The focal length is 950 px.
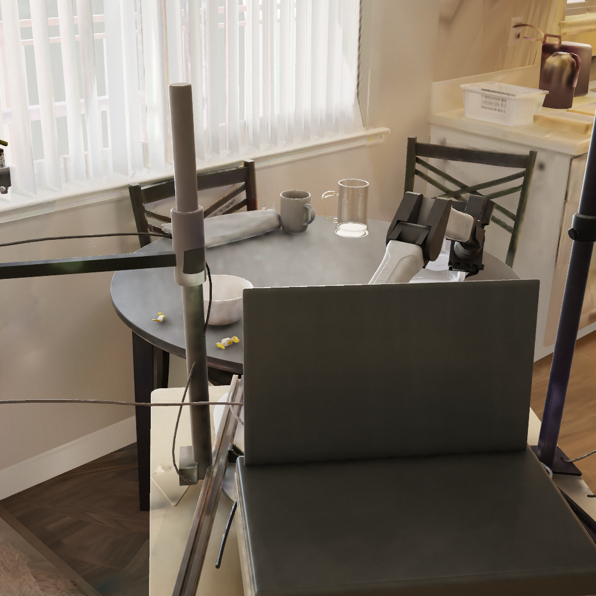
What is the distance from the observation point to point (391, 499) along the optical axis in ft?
4.020

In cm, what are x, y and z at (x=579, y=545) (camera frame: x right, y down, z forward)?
(34.0, 29.9, 114.5)

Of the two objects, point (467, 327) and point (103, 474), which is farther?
point (103, 474)

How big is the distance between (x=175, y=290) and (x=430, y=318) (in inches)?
47.09

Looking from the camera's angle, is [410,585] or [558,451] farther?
[558,451]

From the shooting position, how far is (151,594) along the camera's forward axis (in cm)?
124.9

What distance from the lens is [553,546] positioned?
1143mm

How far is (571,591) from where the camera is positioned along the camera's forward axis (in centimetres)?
111.2

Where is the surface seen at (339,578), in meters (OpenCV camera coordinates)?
(0.047, 0.320, 1.080)

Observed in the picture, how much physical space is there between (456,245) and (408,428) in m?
0.875

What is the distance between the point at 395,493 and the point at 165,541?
0.349 m

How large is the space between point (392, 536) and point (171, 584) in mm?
320

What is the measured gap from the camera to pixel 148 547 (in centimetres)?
259.1

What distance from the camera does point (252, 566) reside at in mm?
1099

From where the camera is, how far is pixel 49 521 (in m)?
2.685

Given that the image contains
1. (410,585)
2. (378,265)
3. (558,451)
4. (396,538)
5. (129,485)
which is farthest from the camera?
(129,485)

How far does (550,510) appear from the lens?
1210mm

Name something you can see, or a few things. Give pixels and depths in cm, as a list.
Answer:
- clear glass mug [355,200]: 271.7 cm
- gray folded cloth [227,227]: 272.4 cm
- chair [526,160]: 324.6 cm
